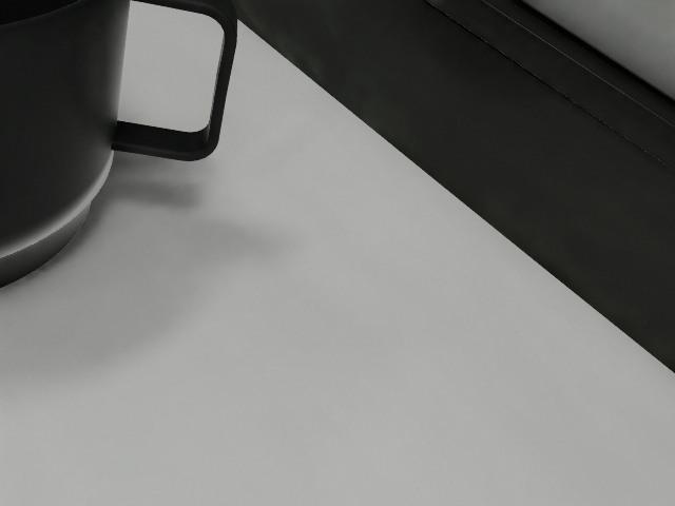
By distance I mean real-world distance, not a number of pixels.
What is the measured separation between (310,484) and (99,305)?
0.082 meters

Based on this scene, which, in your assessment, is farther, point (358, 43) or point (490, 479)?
point (358, 43)

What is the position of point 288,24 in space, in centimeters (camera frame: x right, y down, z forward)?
(-2.3, -10.8, 32.5)

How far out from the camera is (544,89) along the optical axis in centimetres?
24.5

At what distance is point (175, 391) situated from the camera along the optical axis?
0.193 metres

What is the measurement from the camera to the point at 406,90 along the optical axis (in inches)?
11.38

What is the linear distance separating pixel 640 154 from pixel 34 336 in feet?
0.650

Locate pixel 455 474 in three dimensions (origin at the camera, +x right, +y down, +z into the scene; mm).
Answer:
(34, 64, 198)

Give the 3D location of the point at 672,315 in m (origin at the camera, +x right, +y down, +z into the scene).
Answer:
(0.119, 0.022, 0.243)

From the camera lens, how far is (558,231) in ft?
0.862

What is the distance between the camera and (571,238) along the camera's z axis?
0.260 m

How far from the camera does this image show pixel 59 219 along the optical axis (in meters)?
0.194

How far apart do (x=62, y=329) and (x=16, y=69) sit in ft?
0.262

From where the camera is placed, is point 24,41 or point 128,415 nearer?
point 24,41

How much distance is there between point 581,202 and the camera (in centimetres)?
25.1

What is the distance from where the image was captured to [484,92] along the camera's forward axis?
0.862 feet

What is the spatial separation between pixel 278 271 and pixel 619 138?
0.407 ft

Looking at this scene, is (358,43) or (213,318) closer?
(213,318)

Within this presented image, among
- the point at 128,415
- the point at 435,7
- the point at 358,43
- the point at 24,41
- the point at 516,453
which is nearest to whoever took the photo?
the point at 24,41

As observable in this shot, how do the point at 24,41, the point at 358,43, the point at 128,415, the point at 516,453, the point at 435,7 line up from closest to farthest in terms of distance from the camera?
the point at 24,41
the point at 128,415
the point at 516,453
the point at 435,7
the point at 358,43

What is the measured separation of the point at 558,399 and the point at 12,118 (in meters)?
0.182

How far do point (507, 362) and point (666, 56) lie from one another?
0.110m

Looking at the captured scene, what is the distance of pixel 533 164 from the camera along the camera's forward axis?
0.260 metres
